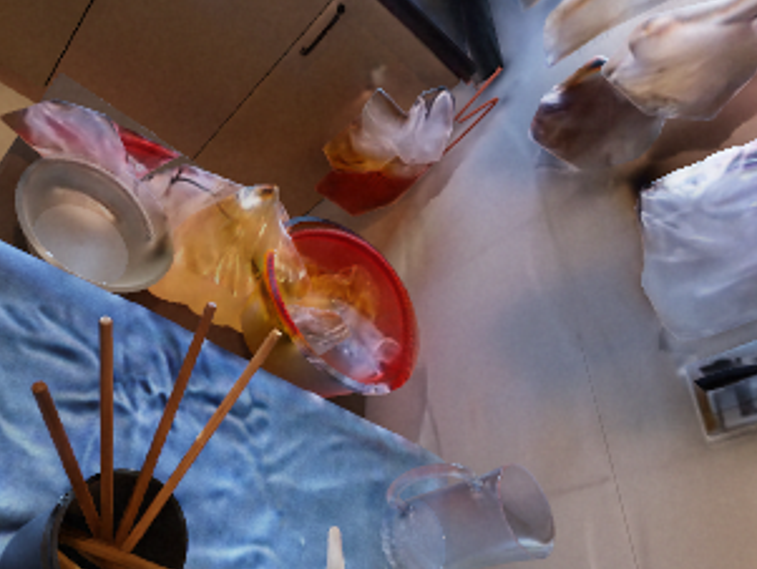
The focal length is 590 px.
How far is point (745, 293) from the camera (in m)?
0.617
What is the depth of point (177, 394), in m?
0.322
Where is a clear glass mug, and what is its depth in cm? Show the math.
Position in the image: (509, 502)
Endpoints: (379, 530), (547, 500)
Apparent span = √((547 − 379)² + (530 − 500)²) = 171 px
True span ≈ 16.9 cm
Depth = focal length × true span ÷ apparent span = 590 × 16.9 ÷ 171 = 58.3 cm
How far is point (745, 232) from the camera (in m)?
0.576
